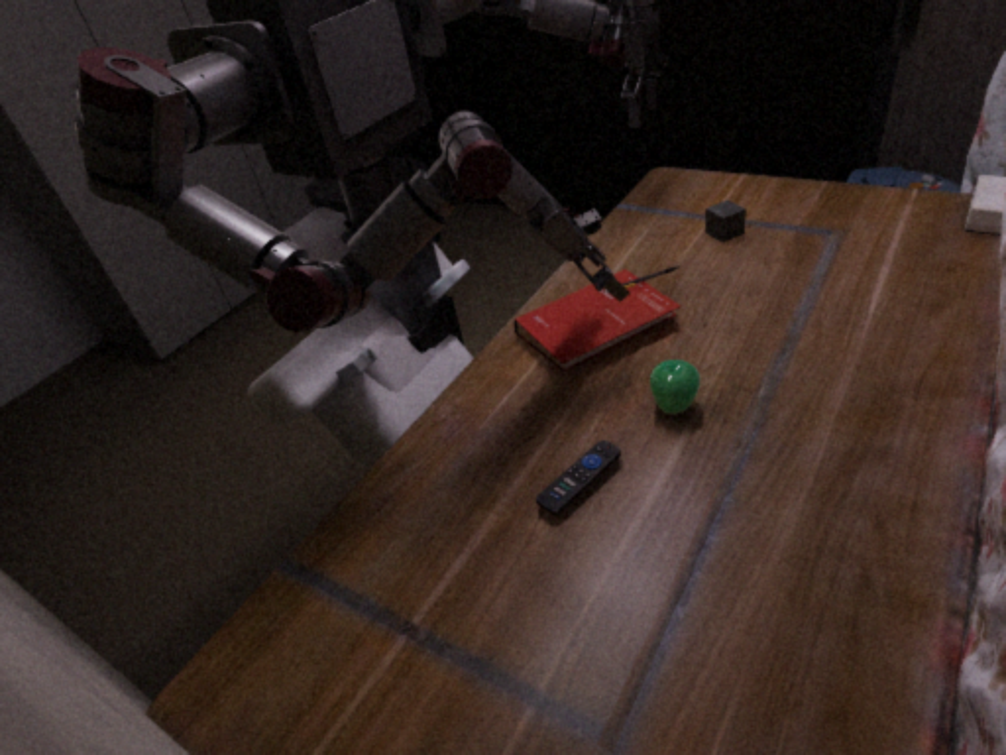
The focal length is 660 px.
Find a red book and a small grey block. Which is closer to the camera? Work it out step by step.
Red book: at (568, 317), depth ≈ 113.9 cm
Small grey block: at (718, 225), depth ≈ 130.3 cm
Compare the depths: 113.9 < 130.3
Closer: red book
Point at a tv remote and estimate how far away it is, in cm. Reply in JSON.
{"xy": [564, 490], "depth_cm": 87.5}
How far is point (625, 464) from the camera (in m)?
0.916
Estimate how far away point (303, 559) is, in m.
0.882
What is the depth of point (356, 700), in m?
0.723
